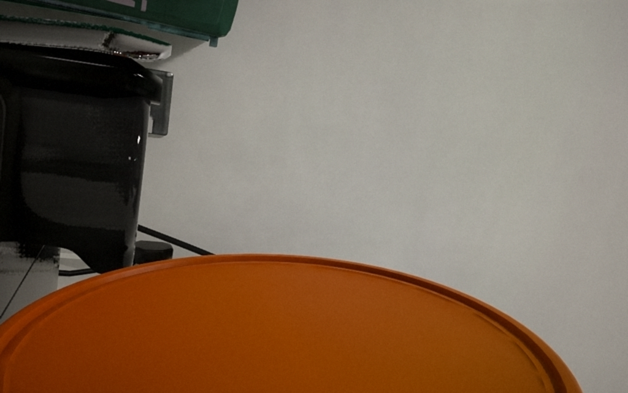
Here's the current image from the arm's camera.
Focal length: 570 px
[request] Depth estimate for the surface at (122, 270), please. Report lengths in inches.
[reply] The camera is 3.9 inches from the surface at (122, 270).
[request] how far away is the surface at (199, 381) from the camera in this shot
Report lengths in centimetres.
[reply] Estimated at 6.6 centimetres.
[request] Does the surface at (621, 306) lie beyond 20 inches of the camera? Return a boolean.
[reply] True
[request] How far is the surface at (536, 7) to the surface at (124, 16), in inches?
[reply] roughly 23.2 inches
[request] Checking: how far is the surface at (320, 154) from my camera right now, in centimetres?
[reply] 80.0 centimetres, roughly.
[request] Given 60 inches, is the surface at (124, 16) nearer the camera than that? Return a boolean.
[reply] True
